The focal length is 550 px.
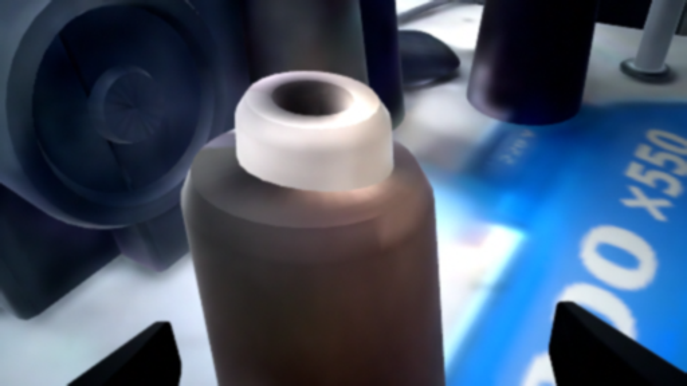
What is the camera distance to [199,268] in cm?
9.1

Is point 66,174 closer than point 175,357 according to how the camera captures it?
No

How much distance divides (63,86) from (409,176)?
13.1cm

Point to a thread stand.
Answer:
[658, 24]

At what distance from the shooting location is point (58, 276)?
0.217 m

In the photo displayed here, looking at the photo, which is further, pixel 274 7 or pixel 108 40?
pixel 274 7

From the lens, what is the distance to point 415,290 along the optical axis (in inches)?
3.63

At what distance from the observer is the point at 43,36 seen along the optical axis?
0.517ft

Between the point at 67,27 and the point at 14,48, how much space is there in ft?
0.068

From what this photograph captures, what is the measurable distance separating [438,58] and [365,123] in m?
0.291

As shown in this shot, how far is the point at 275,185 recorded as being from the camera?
8.5 centimetres

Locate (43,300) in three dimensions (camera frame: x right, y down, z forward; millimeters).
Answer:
(-118, 42, 215)

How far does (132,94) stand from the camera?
7.43 inches

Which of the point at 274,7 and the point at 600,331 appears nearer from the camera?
the point at 600,331

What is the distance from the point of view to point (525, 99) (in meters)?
0.302

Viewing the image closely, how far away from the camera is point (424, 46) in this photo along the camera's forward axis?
362 mm

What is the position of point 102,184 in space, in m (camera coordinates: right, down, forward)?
(-0.086, -0.003, 0.194)
